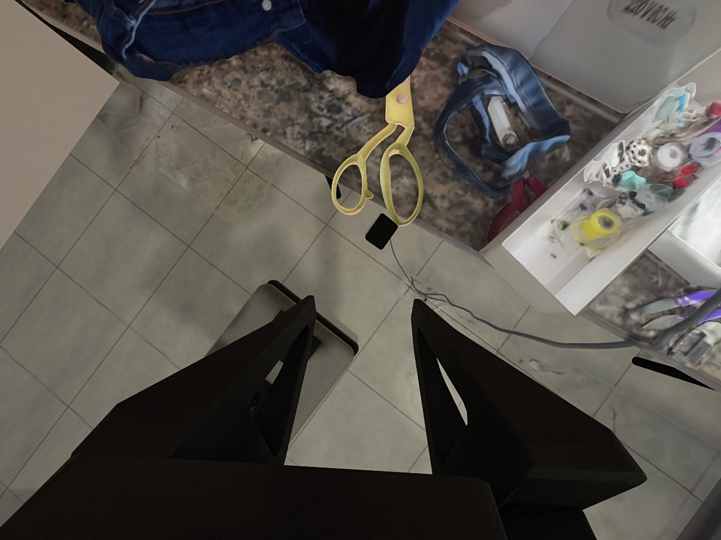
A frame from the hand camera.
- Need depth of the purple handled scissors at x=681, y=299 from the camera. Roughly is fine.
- The purple handled scissors at x=681, y=299 sits about 20 cm away.
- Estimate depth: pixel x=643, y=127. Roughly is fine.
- Roughly 20 cm.
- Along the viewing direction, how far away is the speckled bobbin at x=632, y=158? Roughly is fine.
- That's 18 cm.
